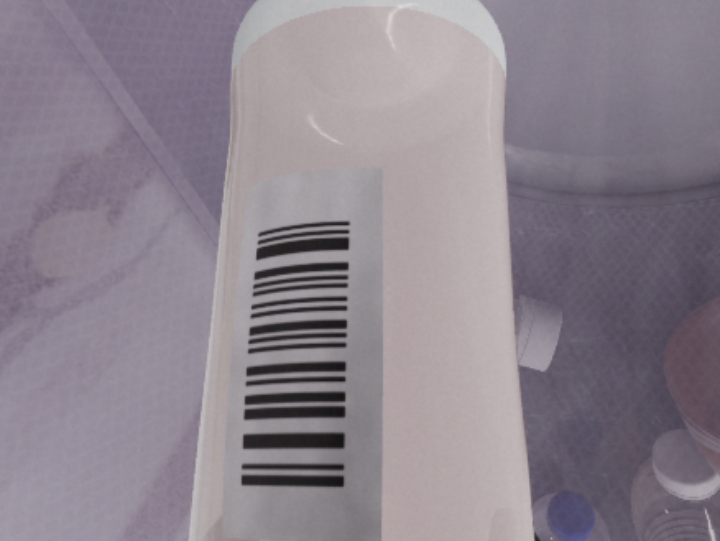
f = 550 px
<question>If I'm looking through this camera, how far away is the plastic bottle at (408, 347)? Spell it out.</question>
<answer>seven centimetres</answer>
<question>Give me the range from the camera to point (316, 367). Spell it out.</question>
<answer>seven centimetres</answer>
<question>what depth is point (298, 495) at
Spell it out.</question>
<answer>seven centimetres</answer>
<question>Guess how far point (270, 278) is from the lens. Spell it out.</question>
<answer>eight centimetres</answer>
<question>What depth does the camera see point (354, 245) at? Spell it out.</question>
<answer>eight centimetres</answer>
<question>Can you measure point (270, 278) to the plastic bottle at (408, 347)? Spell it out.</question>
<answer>two centimetres</answer>
